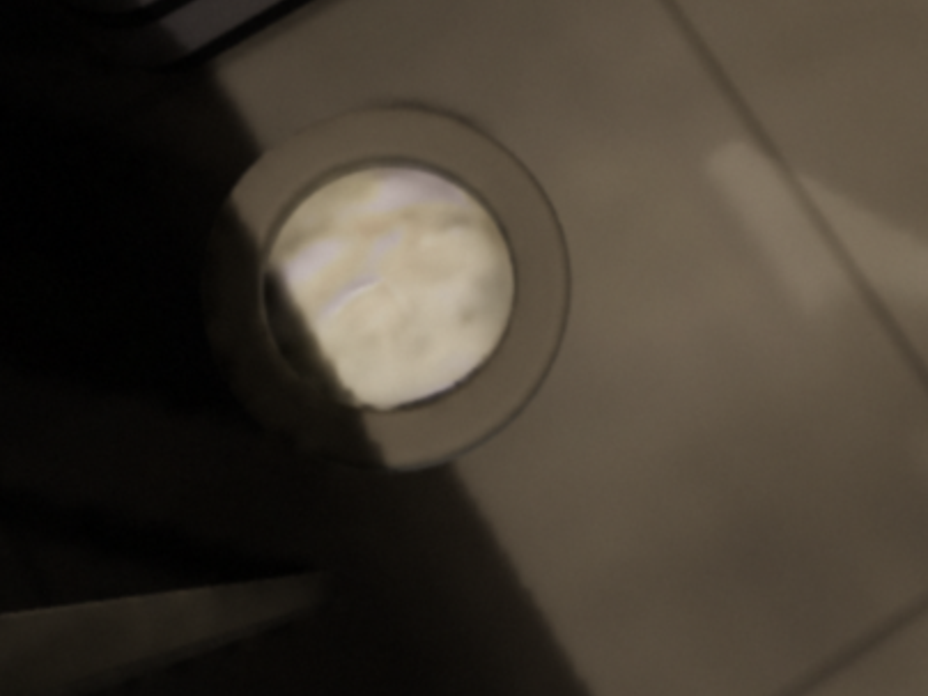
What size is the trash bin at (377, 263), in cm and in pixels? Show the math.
Actual span: about 18.7 cm
Edge pixels: (305, 452), (469, 124)
Span in the image = sqrt((469 - 305)^2 + (452 - 124)^2) = 367 px
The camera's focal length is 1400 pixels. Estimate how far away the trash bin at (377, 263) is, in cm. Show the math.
Depth = focal length * actual span / span in the image = 1400 * 18.7 / 367 = 71.3 cm
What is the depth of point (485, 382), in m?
0.700
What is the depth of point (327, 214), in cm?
73.9
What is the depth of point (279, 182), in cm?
72.2
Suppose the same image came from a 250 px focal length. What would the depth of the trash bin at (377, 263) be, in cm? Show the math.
Depth = focal length * actual span / span in the image = 250 * 18.7 / 367 = 12.7 cm
